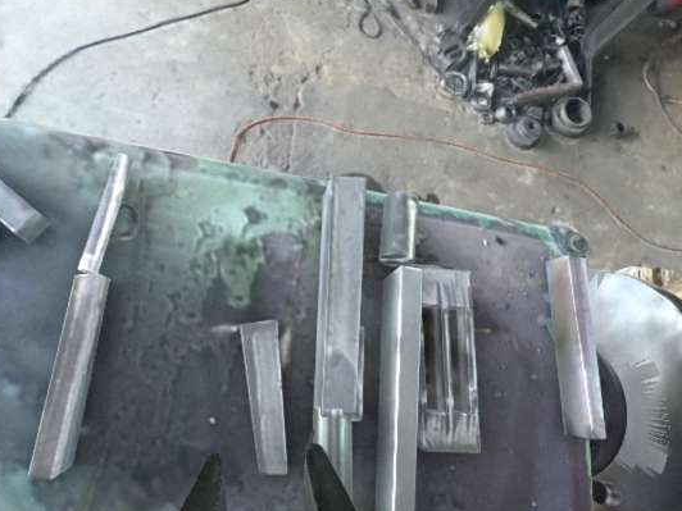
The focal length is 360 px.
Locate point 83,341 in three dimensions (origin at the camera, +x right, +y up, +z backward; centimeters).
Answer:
(-8.6, -2.9, -10.7)

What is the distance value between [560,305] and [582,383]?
34 millimetres

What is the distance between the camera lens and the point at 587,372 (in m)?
0.159

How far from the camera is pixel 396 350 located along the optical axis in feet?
0.433

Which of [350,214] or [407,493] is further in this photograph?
[350,214]

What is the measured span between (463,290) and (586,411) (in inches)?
2.79

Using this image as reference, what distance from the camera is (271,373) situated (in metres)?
0.121

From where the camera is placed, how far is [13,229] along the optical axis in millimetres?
113

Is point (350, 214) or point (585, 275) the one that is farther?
point (585, 275)

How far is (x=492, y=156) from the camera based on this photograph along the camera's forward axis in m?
1.882

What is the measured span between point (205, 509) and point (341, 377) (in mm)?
67

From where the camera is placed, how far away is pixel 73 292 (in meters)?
0.112

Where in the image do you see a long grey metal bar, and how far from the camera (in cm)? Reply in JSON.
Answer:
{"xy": [344, 342], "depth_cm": 12.9}

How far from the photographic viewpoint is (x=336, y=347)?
0.416 ft

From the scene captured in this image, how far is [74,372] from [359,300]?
0.329ft

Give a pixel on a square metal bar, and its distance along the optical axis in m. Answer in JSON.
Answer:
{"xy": [394, 432], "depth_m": 0.122}

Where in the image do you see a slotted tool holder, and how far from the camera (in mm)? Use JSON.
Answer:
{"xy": [444, 391], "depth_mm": 136}

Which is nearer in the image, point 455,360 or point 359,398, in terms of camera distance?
point 359,398

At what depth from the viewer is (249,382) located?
0.118 metres

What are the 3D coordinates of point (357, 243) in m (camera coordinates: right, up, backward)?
(0.005, 0.002, -0.143)
